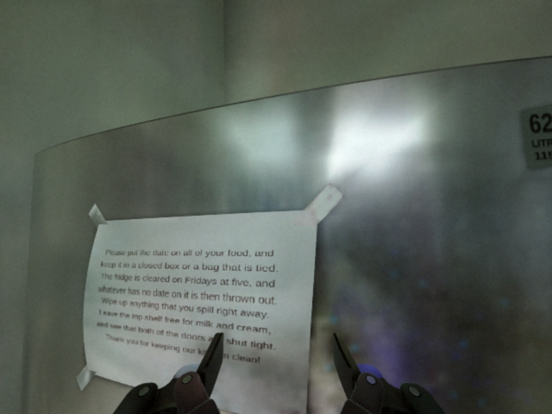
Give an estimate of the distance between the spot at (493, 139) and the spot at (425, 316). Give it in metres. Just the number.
0.154

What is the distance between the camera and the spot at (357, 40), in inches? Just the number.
38.1

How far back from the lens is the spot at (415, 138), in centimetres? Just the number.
14.7

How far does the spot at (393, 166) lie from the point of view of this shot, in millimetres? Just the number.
149

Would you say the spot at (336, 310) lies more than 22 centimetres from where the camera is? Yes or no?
no

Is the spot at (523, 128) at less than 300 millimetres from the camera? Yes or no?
yes

